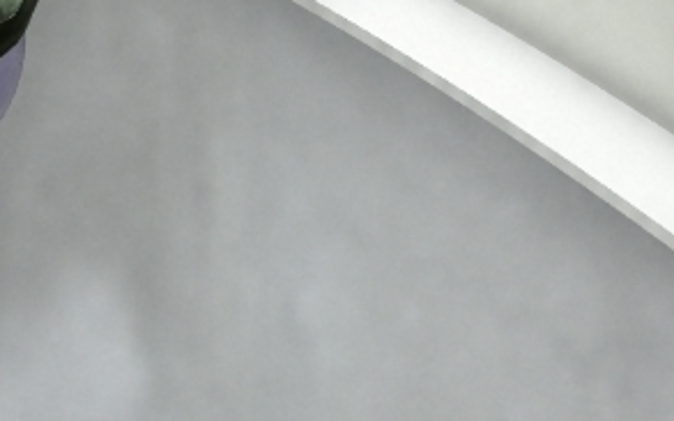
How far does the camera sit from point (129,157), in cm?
36.8 cm
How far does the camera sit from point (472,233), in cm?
32.2 cm
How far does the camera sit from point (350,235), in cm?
34.1 cm
